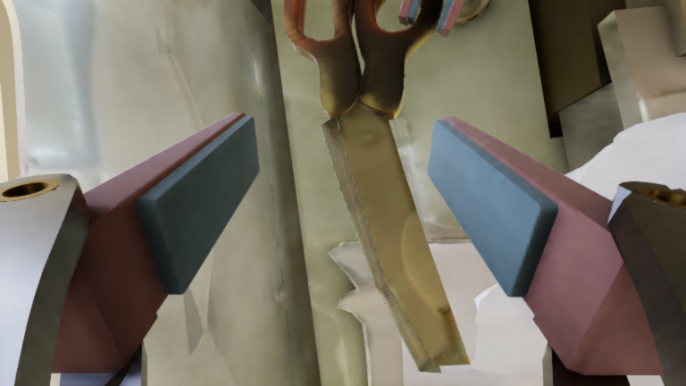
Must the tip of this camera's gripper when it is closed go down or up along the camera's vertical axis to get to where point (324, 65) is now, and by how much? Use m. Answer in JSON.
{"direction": "up", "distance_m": 0.045}

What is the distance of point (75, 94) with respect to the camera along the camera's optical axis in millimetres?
172

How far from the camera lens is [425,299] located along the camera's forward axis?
0.122 metres

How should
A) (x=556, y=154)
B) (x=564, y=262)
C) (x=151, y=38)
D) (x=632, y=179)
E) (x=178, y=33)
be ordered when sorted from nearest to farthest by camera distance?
(x=564, y=262) → (x=632, y=179) → (x=151, y=38) → (x=178, y=33) → (x=556, y=154)

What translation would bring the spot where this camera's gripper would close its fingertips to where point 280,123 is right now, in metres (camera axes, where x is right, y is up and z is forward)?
(-0.079, 0.070, 0.280)

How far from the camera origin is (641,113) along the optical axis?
16.3 centimetres

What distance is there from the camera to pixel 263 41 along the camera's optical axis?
14.46 inches

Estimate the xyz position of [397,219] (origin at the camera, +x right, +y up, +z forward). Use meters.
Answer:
(0.023, -0.011, 0.132)

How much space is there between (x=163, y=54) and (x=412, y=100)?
200 millimetres

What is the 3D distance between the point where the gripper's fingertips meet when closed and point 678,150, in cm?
14.7

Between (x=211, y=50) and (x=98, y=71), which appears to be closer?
(x=98, y=71)

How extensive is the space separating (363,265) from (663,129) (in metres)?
0.200

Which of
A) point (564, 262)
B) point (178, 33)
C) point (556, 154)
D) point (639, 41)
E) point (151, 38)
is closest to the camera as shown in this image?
point (564, 262)

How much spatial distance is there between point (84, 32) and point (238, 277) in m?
0.190

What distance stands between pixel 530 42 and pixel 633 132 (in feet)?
0.535

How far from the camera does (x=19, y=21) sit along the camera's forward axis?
0.175 m

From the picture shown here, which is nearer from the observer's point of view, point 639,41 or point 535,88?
point 639,41

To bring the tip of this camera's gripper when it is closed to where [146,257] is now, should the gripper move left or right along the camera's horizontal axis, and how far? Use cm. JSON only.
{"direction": "left", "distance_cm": 3.2}

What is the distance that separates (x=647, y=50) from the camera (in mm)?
163

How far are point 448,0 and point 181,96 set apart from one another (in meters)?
0.166

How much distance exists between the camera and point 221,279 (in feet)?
0.764

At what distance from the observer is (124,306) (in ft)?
0.145

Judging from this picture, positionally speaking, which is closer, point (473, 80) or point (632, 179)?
point (632, 179)

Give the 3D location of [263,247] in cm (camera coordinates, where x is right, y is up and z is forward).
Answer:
(-7.9, -5.4, 30.4)

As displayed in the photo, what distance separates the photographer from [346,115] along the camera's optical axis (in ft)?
0.479

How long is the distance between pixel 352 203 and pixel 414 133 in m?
0.169

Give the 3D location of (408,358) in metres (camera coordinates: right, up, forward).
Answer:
(0.056, -0.142, 0.262)
